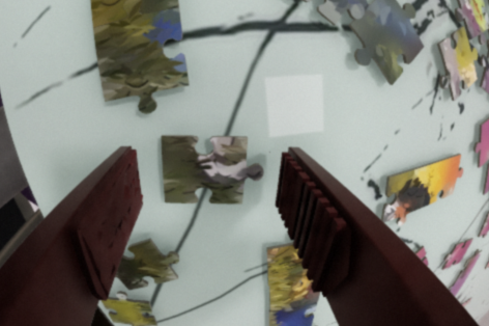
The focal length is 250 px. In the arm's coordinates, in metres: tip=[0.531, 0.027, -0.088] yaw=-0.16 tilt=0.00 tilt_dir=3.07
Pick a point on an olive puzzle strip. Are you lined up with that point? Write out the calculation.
Olive puzzle strip: at (119, 8)
Going straight down, the gripper lands at: (209, 166)
Offset right in the picture ≈ -0.033 m
Offset up in the picture ≈ 0.059 m
Picture right, in the arm's axes = (cos(yaw), sin(yaw)) = (cos(-0.16), sin(-0.16)) = (0.987, -0.159)
Picture up, in the arm's axes = (-sin(yaw), cos(yaw)) = (0.159, 0.987)
Move = offset right · picture right + offset up · picture up = -0.033 · (0.987, -0.159) + 0.059 · (0.159, 0.987) = (-0.023, 0.063) m
Goal = tip + move = (0.531, 0.027) + (-0.023, 0.063) = (0.508, 0.090) m
Distance to move = √((-0.023)² + 0.063²) = 0.067 m
Lined up (within 0.02 m)? 0.067 ≥ 0.02, so no
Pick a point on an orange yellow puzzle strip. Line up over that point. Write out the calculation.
Orange yellow puzzle strip: at (404, 187)
Going straight down, the gripper lands at: (209, 166)
Offset right in the picture ≈ 0.098 m
Offset up in the picture ≈ -0.011 m
Picture right, in the arm's axes = (cos(yaw), sin(yaw)) = (cos(-0.16), sin(-0.16)) = (0.987, -0.159)
Picture up, in the arm's axes = (-sin(yaw), cos(yaw)) = (0.159, 0.987)
Move = offset right · picture right + offset up · picture up = 0.098 · (0.987, -0.159) + (-0.011) · (0.159, 0.987) = (0.095, -0.026) m
Goal = tip + move = (0.531, 0.027) + (0.095, -0.026) = (0.626, 0.001) m
Distance to move = √(0.095² + (-0.026)²) = 0.098 m
Lined up before moving (within 0.02 m)? 0.098 ≥ 0.02, so no
